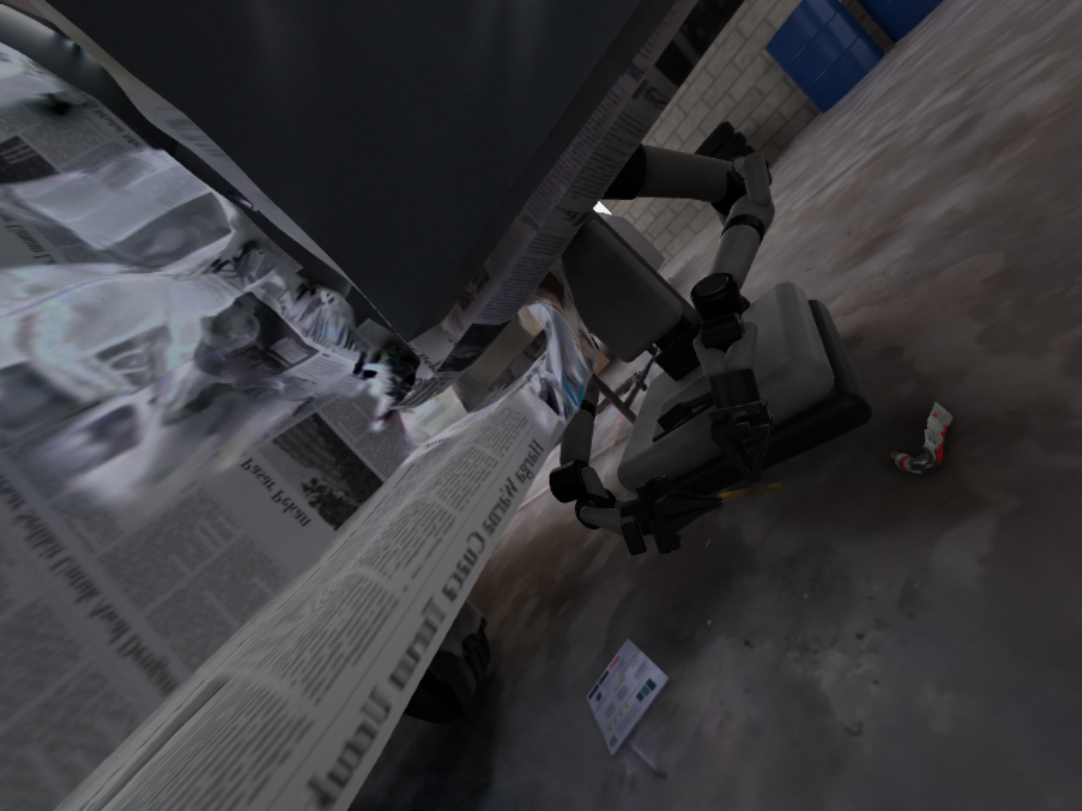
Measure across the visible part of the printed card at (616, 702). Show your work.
Actual size: about 13.9 cm
Endpoints: (598, 727), (649, 658)
Size in the image = sqrt((649 - 598)^2 + (727 - 658)^2) = 86 px
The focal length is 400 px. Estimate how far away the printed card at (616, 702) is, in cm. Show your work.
Distance from the camera = focal length * actual size / size in the image = 400 * 13.9 / 86 = 64.7 cm
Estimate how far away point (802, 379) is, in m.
0.643
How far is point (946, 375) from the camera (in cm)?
64.2
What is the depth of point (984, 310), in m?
0.675
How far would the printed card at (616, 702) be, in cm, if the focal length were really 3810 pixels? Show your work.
Distance from the camera = focal length * actual size / size in the image = 3810 * 13.9 / 86 = 615.8 cm
